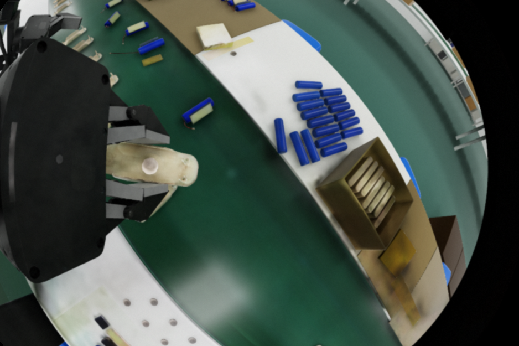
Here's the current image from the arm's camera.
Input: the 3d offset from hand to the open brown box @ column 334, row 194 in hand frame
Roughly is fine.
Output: Move the gripper 9 inches to the right, 2 inches down and 8 inches forward.
